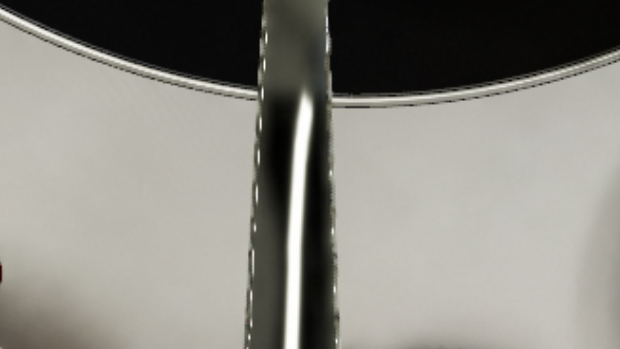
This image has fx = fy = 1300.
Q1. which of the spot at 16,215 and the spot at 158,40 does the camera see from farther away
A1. the spot at 16,215

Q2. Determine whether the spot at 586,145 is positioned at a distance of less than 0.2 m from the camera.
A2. no

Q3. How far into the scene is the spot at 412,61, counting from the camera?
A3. 0.250 m

